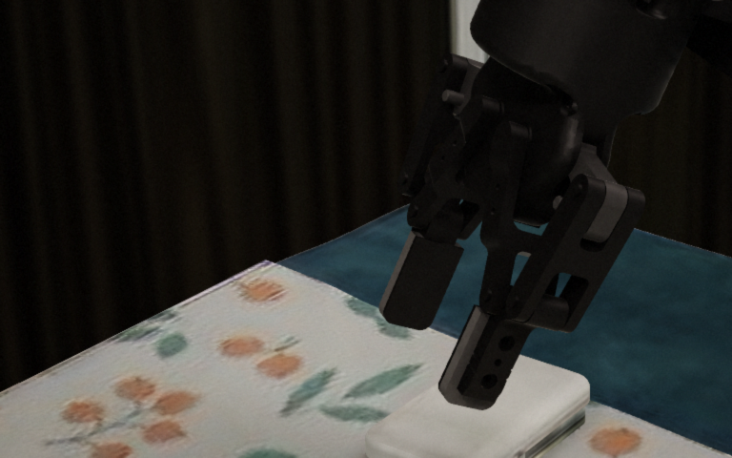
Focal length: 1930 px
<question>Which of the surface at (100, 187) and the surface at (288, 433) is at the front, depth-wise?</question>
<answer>The surface at (288, 433).</answer>
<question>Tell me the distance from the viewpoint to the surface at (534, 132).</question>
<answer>0.694 meters.</answer>
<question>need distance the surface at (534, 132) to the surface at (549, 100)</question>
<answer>0.013 meters.</answer>
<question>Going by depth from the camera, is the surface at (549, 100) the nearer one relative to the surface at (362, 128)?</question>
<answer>Yes.</answer>
